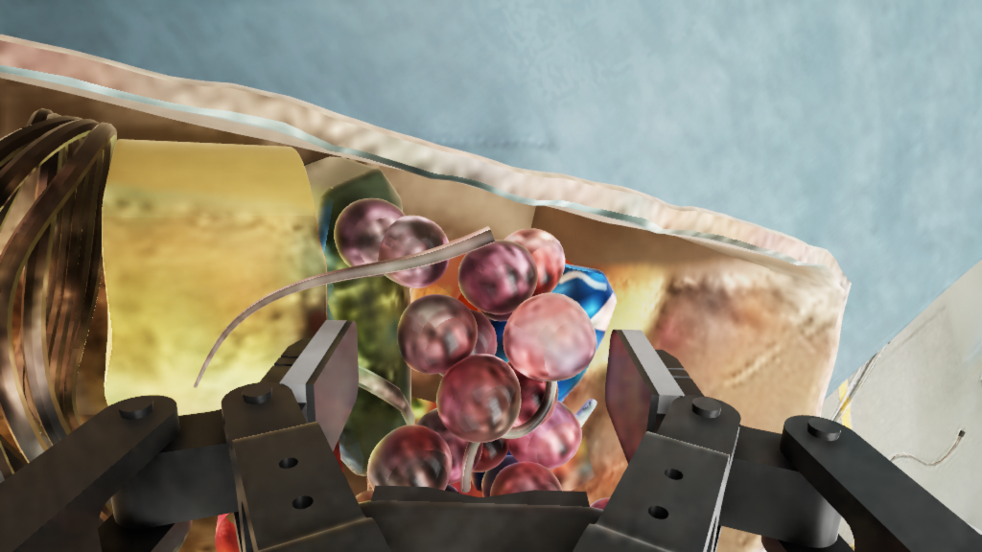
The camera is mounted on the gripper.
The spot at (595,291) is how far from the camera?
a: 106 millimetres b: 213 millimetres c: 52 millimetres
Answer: b: 213 millimetres
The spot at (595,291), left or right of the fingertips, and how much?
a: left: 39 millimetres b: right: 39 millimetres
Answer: b: right: 39 millimetres
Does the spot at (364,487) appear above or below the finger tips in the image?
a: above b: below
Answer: b: below
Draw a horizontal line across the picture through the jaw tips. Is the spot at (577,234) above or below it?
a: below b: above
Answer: b: above
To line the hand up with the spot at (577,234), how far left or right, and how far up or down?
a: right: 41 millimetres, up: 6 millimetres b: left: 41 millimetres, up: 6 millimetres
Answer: a: right: 41 millimetres, up: 6 millimetres
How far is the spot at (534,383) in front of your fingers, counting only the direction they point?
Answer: 9 millimetres
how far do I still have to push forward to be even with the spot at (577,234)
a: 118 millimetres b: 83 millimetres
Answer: a: 118 millimetres
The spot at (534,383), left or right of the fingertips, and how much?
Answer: Right: 14 millimetres
